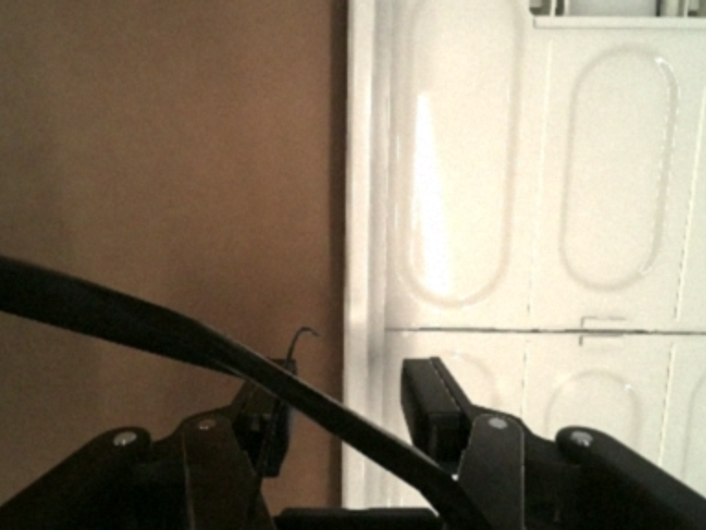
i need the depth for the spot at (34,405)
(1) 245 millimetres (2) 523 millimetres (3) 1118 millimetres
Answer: (1) 245 millimetres
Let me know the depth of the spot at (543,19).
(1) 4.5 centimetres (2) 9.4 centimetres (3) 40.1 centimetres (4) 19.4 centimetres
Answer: (4) 19.4 centimetres
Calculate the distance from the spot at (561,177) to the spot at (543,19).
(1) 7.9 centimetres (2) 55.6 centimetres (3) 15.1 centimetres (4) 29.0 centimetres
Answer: (1) 7.9 centimetres
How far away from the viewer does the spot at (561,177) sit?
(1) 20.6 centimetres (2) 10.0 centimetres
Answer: (1) 20.6 centimetres
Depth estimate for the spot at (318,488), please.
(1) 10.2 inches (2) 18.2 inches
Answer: (1) 10.2 inches
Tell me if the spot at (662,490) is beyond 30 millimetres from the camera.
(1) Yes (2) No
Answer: (1) Yes
